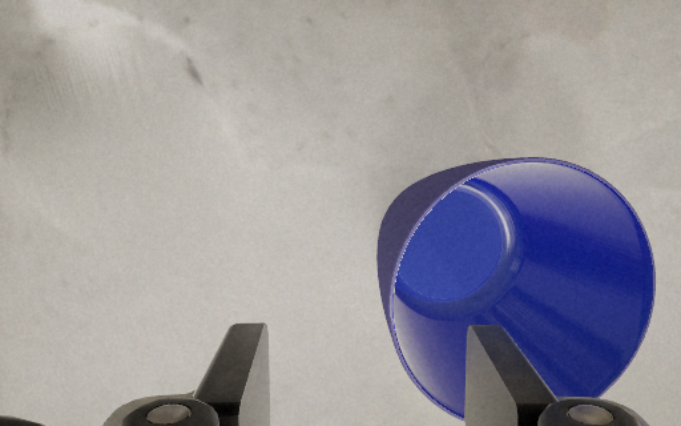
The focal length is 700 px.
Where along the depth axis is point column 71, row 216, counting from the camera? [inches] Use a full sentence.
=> The camera's distance to point column 71, row 216 comes out to 9.8in.
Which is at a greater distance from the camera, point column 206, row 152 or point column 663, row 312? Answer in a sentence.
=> Checking point column 206, row 152 against point column 663, row 312, the farther from the camera turns out to be point column 663, row 312.
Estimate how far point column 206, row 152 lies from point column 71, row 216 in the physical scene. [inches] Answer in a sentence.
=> In the real scene, point column 71, row 216 and point column 206, row 152 are separated by 2.1in, point to point.
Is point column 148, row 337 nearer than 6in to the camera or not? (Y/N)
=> N.
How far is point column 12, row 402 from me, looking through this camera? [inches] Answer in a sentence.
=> In camera coordinates, point column 12, row 402 has a depth of 10.1in.
